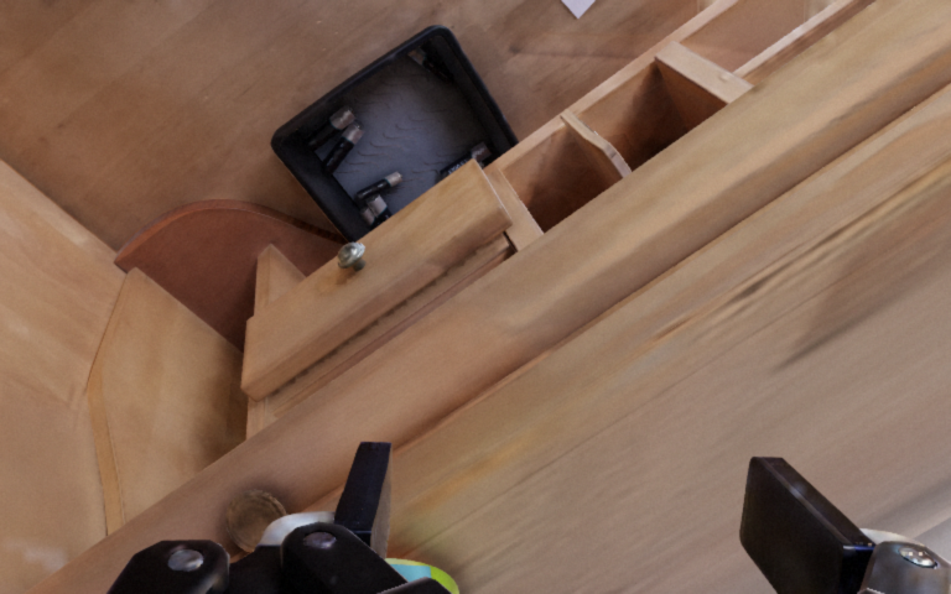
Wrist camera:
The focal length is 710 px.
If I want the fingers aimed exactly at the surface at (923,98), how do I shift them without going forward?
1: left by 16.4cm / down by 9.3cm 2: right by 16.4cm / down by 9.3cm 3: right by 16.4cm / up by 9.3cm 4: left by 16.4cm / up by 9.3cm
3
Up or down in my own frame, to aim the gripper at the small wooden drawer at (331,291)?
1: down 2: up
1
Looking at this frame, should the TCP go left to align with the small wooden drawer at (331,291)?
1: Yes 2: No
1
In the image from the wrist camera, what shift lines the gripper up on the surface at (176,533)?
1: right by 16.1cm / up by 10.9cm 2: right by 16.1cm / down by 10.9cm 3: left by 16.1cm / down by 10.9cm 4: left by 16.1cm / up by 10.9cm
3
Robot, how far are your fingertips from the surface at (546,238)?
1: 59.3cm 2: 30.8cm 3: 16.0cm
3
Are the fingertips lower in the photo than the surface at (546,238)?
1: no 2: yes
2
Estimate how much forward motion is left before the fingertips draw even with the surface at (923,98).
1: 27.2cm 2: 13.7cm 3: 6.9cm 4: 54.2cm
2
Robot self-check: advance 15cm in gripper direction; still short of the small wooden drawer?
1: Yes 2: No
1
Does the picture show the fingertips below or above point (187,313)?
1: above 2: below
2
